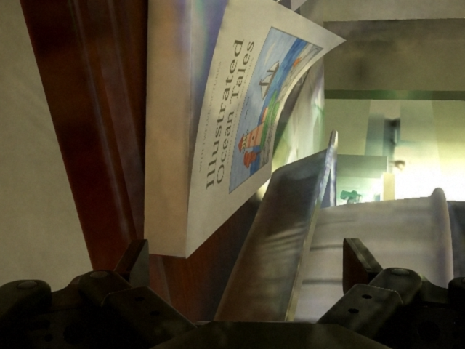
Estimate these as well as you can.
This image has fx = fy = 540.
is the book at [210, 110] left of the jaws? Yes.
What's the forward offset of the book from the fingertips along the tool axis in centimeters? 5.1
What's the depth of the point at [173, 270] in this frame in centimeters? 29.7
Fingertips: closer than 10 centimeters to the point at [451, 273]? No.
